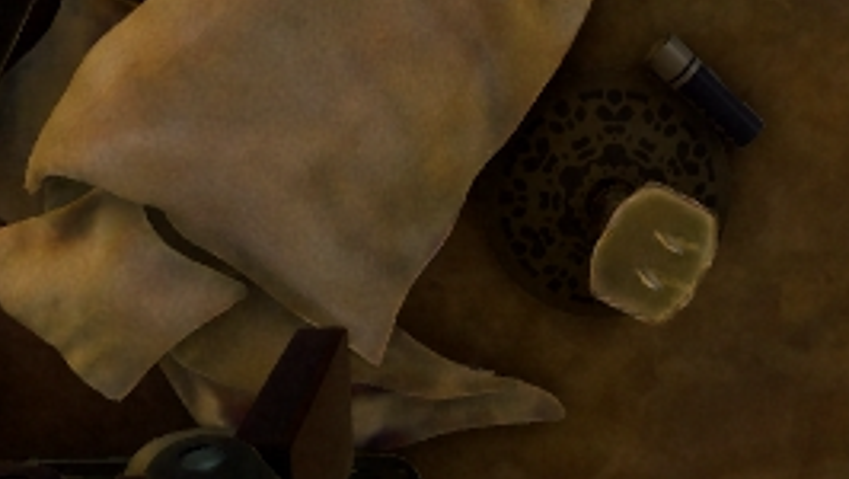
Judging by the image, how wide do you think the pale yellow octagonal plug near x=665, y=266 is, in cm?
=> Around 3.4 cm.
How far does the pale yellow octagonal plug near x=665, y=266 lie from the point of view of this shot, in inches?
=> Around 15.1 in.
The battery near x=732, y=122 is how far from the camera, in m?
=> Around 0.458 m.
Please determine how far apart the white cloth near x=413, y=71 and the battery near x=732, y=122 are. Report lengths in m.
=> Around 0.121 m.
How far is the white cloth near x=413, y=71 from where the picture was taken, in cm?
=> Around 41.4 cm.
